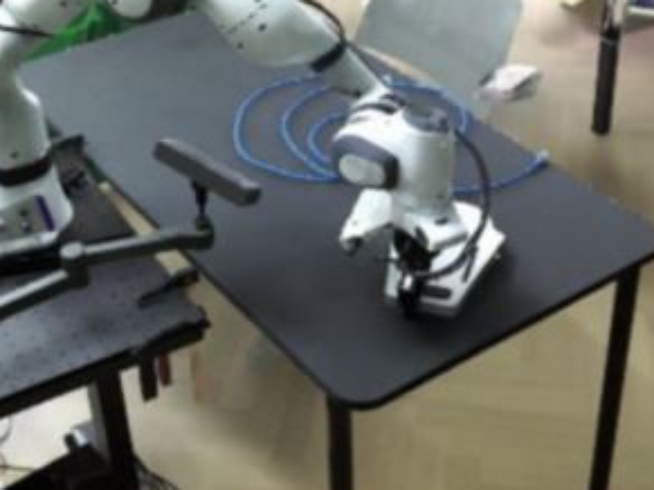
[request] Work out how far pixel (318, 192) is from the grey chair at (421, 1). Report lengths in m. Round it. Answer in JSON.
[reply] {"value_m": 0.9}
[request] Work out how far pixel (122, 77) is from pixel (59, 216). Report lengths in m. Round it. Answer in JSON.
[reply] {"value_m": 0.6}
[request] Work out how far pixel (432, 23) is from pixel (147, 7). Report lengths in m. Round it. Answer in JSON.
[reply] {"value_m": 1.4}
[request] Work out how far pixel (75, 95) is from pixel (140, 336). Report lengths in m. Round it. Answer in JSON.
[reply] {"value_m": 0.8}
